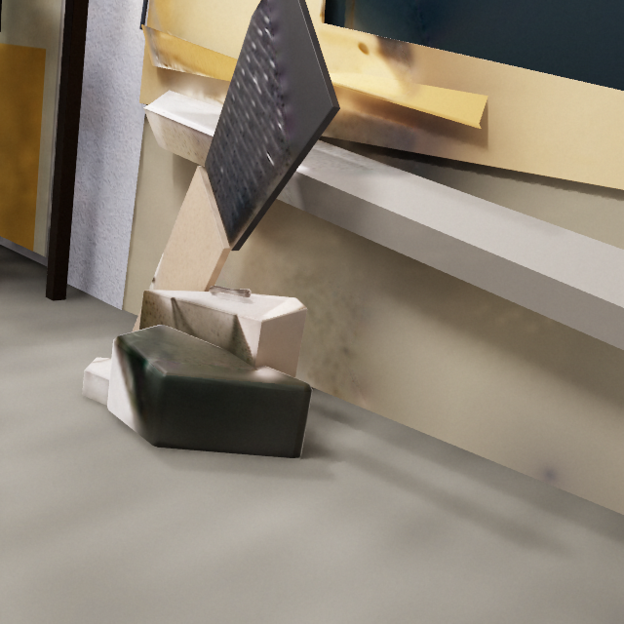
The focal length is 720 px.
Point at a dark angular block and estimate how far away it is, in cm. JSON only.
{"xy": [233, 416], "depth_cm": 98.2}
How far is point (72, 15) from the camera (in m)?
1.396
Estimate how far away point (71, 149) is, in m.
1.473
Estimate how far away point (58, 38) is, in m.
1.612
